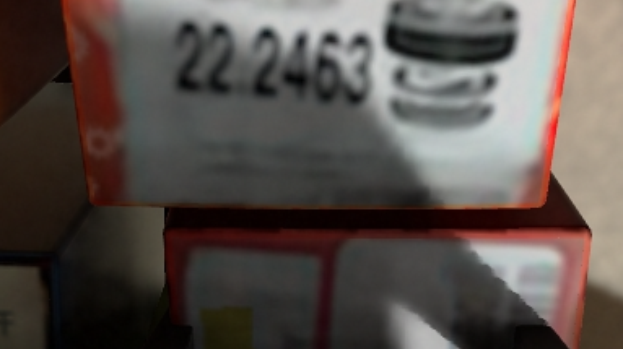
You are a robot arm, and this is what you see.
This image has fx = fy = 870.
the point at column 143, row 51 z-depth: 99 mm.
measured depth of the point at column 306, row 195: 106 mm.
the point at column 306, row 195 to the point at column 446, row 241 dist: 19 mm.
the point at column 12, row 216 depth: 126 mm.
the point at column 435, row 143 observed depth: 103 mm.
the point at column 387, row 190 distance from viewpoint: 106 mm.
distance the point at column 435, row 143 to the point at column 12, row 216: 63 mm.
